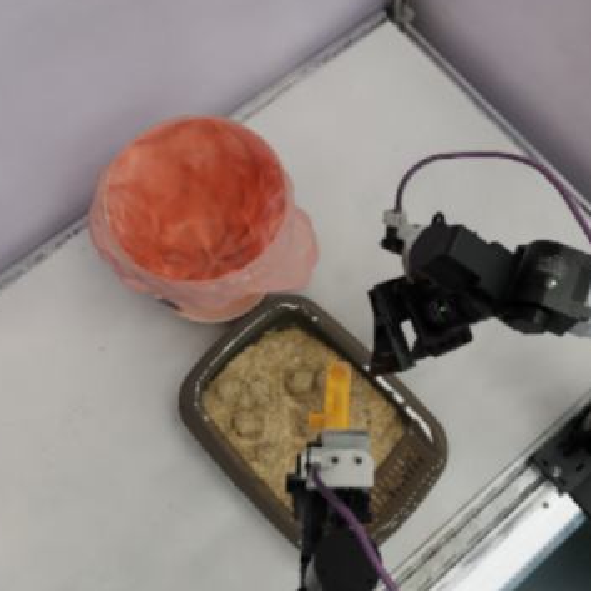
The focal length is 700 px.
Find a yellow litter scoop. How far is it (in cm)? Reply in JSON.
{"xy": [338, 396], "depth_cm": 87.9}
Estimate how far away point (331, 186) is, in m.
1.172
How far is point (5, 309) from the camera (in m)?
1.096
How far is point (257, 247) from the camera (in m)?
1.067
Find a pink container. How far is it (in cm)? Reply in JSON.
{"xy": [164, 164], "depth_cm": 97.0}
